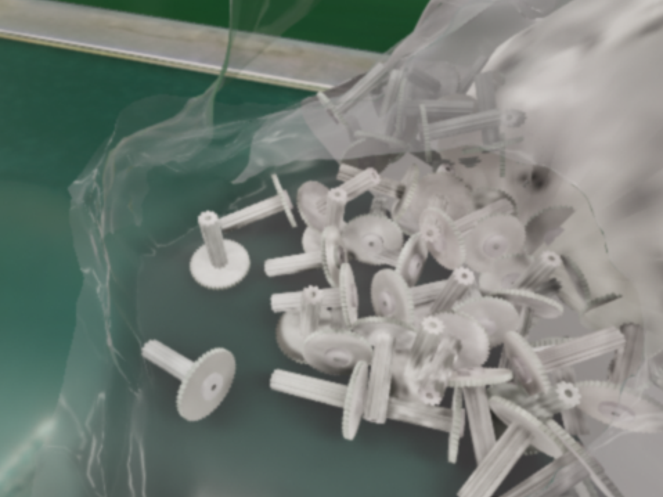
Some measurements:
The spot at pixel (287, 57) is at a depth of 21.9 centimeters.
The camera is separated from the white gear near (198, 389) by 10.4 centimeters.
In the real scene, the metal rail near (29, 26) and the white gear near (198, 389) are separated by 23.6 centimeters, point to point.
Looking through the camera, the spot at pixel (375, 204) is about 15.0 centimeters away.
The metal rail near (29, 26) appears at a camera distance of 21.6 centimeters.
